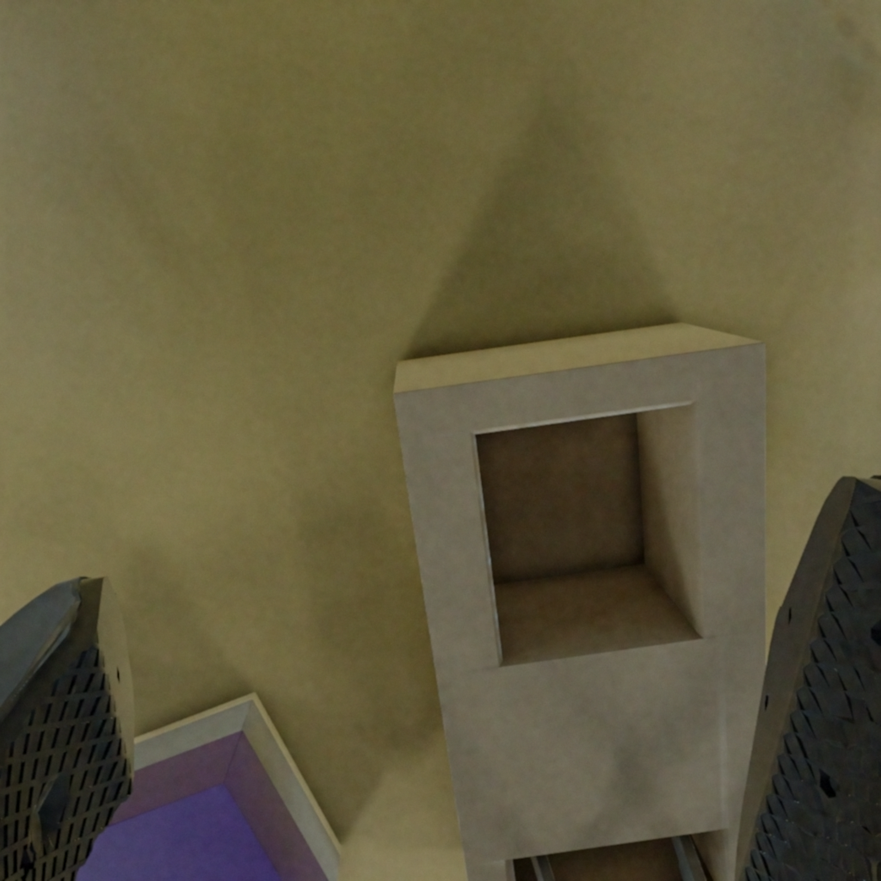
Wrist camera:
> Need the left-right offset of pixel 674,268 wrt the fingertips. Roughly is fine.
It comes to 5 cm right.
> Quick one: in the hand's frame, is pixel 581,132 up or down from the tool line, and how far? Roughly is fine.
Just 5 cm up.
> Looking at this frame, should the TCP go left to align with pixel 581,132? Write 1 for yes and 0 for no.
0
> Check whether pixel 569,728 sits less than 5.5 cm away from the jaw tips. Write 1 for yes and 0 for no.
0
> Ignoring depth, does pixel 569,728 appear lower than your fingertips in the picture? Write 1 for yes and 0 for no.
1.
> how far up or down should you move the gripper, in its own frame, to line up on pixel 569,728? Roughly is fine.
Shift 6 cm down.
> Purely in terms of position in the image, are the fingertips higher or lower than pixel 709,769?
In the image, the fingertips appear higher than pixel 709,769.
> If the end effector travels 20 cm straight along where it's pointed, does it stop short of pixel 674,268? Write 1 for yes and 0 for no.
0
